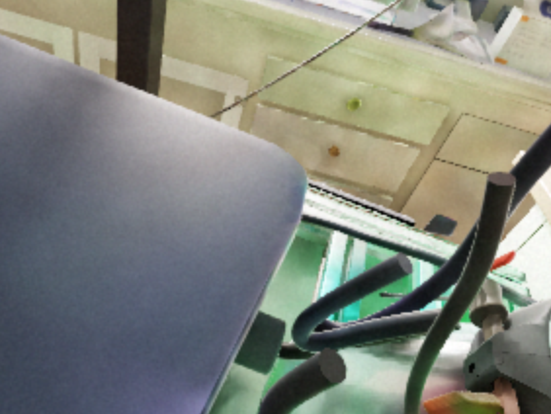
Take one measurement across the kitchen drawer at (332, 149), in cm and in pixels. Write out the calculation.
Real size ≈ 44.7 cm
Edge pixels: (252, 127), (408, 170)
Size in pixels = √((408 - 252)² + (170 - 127)²) = 162 px
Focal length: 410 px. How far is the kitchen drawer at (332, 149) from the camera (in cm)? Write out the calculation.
Distance from the camera = focal length · real size / size in pixels = 410 · 44.7 / 162 = 113.1 cm
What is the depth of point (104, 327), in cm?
16.4
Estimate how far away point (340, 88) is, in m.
1.02
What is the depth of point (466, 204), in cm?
121.3
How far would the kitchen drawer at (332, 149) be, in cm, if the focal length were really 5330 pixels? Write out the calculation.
Distance from the camera = focal length · real size / size in pixels = 5330 · 44.7 / 162 = 1470.7 cm
